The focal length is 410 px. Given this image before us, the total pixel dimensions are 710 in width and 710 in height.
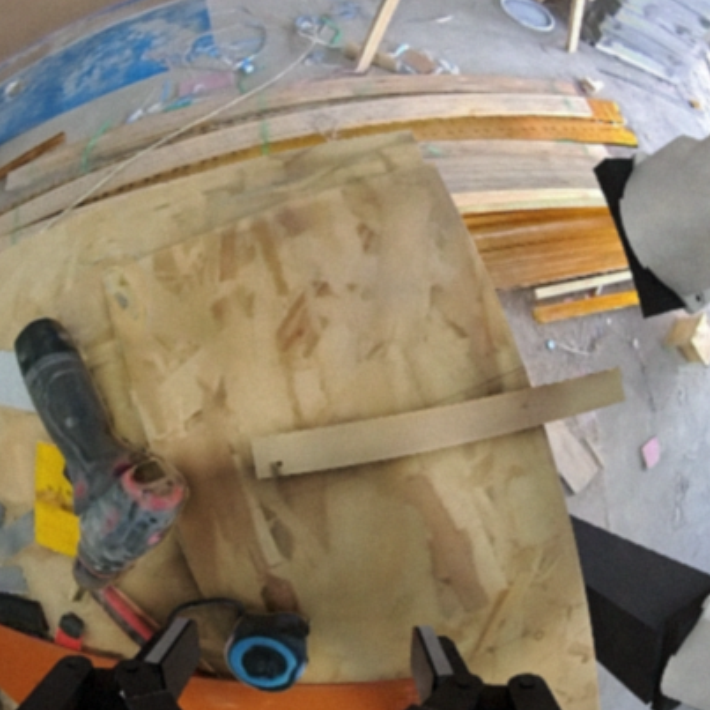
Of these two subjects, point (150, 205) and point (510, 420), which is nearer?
point (510, 420)

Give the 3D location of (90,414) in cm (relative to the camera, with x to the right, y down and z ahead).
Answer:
(-20.4, 4.7, 26.7)

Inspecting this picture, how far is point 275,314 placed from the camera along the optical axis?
0.315 metres

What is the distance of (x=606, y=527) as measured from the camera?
1.118 meters

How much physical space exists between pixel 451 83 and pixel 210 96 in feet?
2.911

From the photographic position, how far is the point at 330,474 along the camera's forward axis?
0.300 m

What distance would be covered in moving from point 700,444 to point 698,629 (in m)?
1.300

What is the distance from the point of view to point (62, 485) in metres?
0.285

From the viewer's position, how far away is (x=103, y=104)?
1.197 meters

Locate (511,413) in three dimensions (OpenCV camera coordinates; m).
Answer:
(0.123, 0.045, 0.302)

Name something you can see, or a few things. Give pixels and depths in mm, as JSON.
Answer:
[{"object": "pale wooden strip", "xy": [349, 444], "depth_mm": 292}, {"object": "ladder", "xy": [386, 4], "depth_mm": 975}]

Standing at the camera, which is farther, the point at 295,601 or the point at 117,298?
the point at 117,298

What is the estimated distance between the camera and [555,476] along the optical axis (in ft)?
1.010

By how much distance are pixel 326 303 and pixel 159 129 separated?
1.304 m

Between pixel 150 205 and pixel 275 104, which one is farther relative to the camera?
pixel 275 104

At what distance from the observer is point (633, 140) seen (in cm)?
129.8

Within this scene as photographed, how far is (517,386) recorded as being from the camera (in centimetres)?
31.7

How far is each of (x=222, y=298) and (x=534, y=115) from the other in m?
1.480
